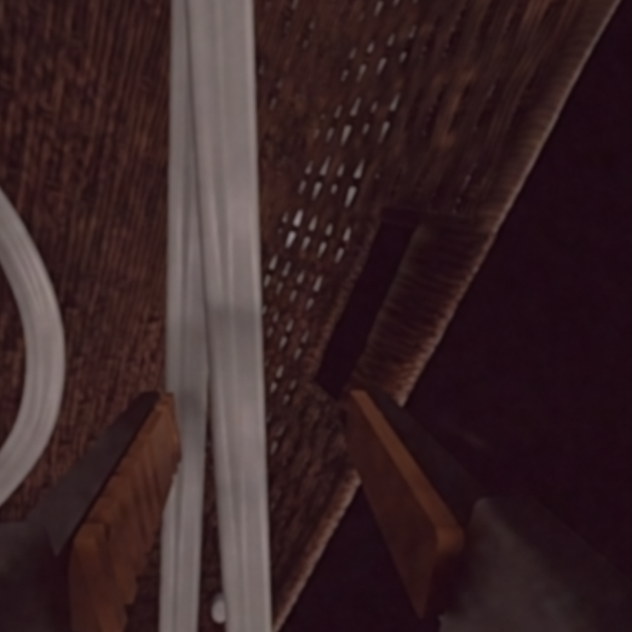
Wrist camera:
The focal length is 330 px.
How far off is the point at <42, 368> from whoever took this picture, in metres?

0.085 metres

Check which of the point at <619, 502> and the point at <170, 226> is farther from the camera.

the point at <619, 502>

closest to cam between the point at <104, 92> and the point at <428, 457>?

the point at <428, 457>

